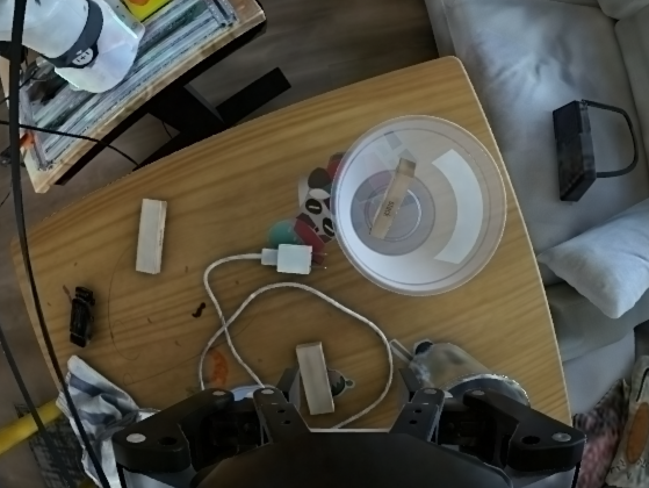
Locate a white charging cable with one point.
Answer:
(266,253)

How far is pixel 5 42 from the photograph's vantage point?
562 millimetres

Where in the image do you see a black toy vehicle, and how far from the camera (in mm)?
(83,302), 371 mm

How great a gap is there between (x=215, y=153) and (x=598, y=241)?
0.86m

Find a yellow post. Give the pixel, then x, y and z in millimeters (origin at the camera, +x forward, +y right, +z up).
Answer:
[19, 432], at (834, -974, -611)

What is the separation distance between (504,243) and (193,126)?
1.01 metres

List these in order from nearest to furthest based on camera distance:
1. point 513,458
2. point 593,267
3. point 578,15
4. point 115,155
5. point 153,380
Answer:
point 513,458 → point 153,380 → point 593,267 → point 578,15 → point 115,155

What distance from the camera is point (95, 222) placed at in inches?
15.04

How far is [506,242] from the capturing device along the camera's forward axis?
363 millimetres

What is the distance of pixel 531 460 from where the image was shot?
8.2 centimetres

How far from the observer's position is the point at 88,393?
384 mm

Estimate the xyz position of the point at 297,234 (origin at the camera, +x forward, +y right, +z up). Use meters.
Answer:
(0.372, -0.026, 0.010)

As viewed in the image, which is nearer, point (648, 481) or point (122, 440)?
point (122, 440)

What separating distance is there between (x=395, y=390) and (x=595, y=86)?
112.7cm

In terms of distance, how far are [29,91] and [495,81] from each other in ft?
3.85

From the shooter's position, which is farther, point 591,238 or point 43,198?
point 43,198

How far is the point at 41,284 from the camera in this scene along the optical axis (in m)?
0.39

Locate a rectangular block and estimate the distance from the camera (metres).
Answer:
[309, 358], 0.364 metres

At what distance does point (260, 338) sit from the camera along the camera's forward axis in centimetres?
37.9

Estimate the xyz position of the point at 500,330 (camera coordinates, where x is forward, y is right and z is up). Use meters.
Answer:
(0.368, 0.186, -0.094)

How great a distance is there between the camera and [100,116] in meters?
0.63
